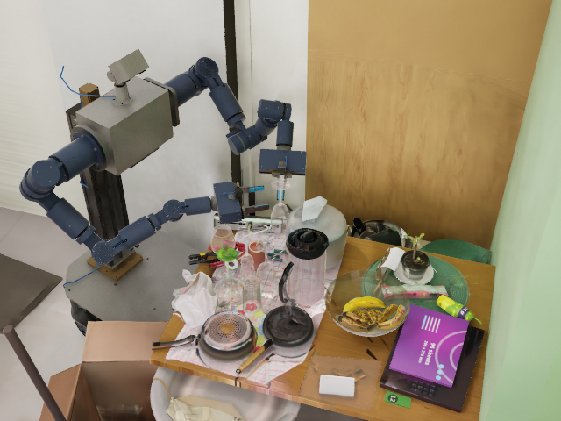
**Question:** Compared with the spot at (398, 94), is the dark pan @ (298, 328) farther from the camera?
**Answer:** No

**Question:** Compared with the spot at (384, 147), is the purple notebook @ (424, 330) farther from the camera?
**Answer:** No

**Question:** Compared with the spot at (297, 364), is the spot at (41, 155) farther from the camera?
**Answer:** Yes

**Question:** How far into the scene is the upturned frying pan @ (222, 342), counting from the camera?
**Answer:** ~2.58 m

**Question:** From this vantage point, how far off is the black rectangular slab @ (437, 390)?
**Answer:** ~2.48 m

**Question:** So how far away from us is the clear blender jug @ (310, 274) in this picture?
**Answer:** ~2.68 m

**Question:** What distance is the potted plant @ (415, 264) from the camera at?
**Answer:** ~2.83 m

